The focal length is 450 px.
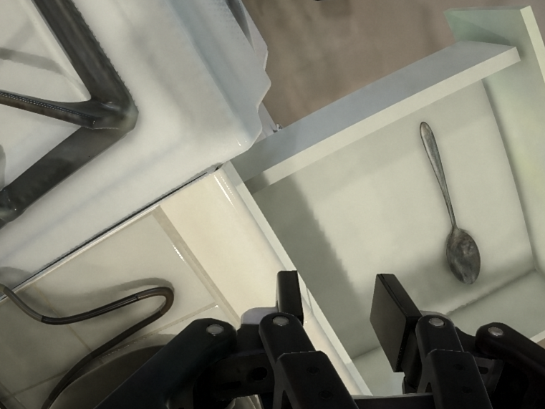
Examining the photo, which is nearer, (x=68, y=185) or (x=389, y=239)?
(x=68, y=185)

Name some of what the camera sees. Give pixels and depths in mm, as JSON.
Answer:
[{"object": "metal spoon", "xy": [468, 265], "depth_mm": 480}, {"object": "burner grate", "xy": [88, 59], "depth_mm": 233}]

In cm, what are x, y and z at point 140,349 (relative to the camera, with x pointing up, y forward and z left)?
(-10.1, 29.5, 9.3)

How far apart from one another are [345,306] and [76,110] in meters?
0.38

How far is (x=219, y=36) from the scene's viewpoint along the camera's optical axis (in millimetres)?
275

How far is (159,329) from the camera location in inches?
11.82

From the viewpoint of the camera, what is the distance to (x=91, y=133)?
0.25m

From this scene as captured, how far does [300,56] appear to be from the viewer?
110.5 centimetres

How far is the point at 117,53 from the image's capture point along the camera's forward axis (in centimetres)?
24.1

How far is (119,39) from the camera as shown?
23.8 centimetres

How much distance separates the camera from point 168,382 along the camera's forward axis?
9.3 cm

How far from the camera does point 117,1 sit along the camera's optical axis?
0.23m

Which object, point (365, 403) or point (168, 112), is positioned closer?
point (365, 403)

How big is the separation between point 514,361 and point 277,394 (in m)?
0.07

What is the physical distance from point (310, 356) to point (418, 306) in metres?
0.45

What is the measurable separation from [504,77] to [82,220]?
369 mm

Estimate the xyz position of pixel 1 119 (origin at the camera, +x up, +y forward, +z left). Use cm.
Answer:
(6.5, 28.1, 19.3)

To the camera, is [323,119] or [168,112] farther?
[323,119]
